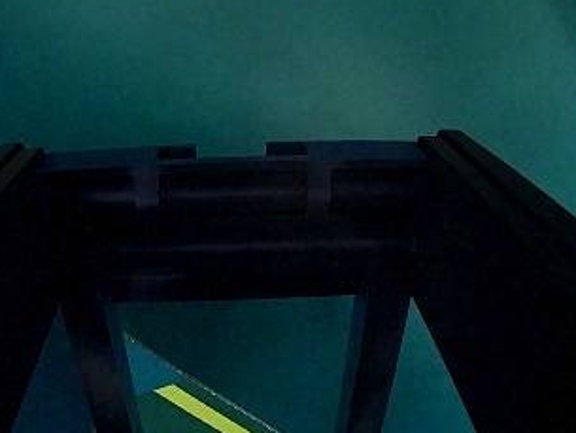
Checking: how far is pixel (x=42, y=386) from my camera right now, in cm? 39.8 cm
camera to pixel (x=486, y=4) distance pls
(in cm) 10.6 cm
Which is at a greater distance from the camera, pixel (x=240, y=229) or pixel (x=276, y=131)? pixel (x=276, y=131)
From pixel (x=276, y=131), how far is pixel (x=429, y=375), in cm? 9.0 cm
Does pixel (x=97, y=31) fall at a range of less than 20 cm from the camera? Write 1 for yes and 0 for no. 1
